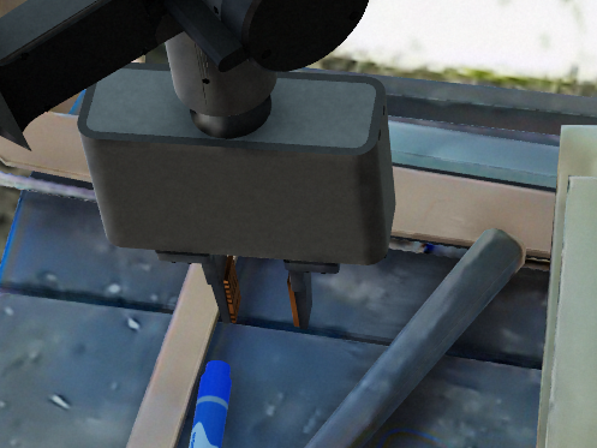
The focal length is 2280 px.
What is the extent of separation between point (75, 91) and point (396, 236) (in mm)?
567

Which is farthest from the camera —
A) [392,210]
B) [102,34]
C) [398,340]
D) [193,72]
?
[398,340]

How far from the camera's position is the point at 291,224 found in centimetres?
105.8

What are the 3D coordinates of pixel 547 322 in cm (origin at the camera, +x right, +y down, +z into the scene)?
(12.9, 5.1, 118.4)

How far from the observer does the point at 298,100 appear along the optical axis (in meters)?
1.033

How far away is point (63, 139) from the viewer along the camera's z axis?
4.918 ft

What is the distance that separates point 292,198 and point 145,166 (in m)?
0.068

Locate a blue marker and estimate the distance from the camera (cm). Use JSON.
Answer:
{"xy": [213, 386], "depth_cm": 136.8}

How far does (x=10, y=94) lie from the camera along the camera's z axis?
2.861 ft

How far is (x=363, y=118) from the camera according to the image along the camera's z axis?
1022mm

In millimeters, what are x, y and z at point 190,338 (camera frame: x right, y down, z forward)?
(-66, 70, 1403)

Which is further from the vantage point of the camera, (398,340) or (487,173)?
(487,173)

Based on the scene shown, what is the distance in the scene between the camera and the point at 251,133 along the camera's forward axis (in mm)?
1023

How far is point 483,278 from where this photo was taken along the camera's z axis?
138.1 cm

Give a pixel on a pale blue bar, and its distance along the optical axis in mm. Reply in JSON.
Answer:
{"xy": [472, 147], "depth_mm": 1464}

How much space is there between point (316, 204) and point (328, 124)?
42mm

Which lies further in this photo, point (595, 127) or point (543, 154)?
point (543, 154)

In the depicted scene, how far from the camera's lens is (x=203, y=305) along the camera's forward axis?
141.7 centimetres

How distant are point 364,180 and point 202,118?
78 mm
